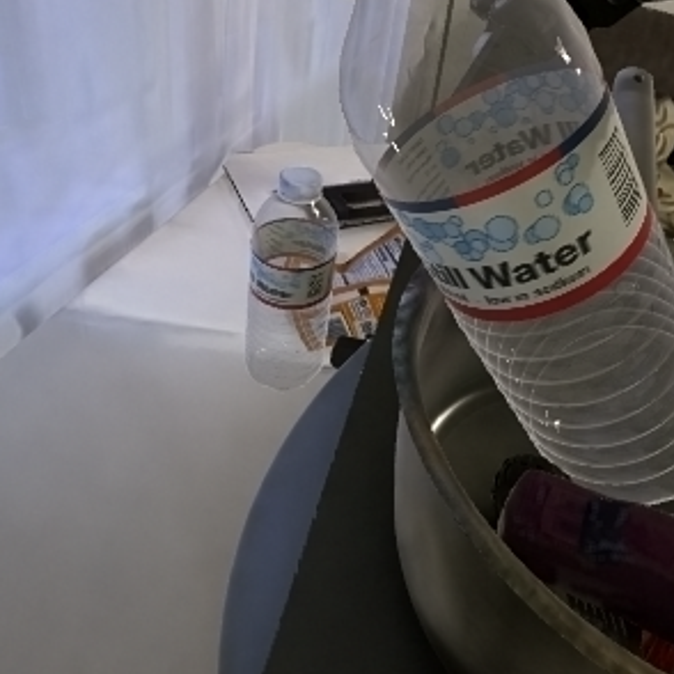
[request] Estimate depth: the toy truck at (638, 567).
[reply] about 14.1 centimeters
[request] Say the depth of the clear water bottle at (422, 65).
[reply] about 9.7 centimeters
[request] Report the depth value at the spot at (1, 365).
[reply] about 50.4 centimeters
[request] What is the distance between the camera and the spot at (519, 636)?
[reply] about 12.3 centimeters
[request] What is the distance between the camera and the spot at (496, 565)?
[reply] about 10.9 centimeters
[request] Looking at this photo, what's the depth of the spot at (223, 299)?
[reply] about 57.3 centimeters
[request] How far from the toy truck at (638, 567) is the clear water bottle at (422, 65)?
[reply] about 12.8 centimeters
